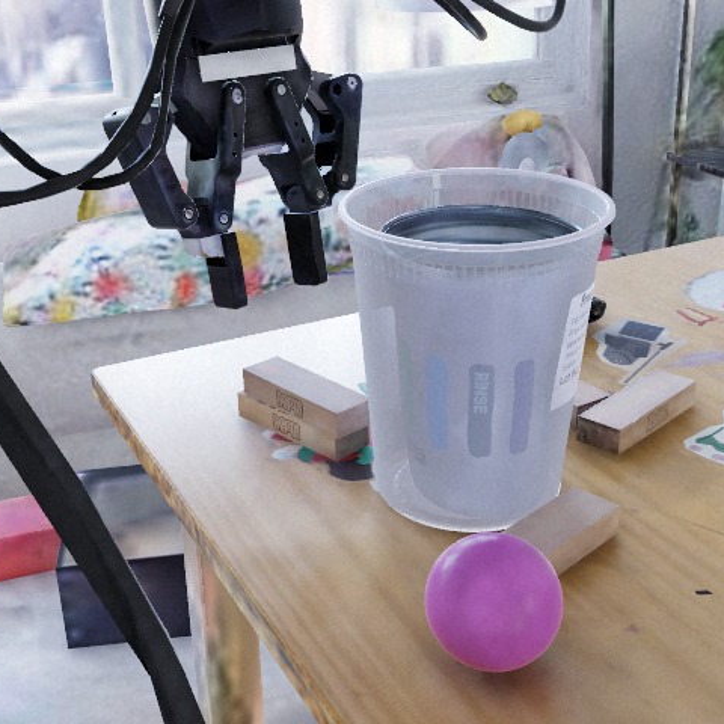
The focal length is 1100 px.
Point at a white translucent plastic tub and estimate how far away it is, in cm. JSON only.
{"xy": [492, 346], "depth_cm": 43.9}
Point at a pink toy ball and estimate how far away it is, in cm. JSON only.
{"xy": [471, 604], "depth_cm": 37.9}
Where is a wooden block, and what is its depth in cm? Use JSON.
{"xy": [308, 400], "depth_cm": 55.1}
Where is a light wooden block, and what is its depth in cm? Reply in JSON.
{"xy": [665, 395], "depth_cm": 57.2}
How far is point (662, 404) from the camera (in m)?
0.57
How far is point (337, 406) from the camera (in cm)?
54.3
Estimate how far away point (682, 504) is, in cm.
50.3
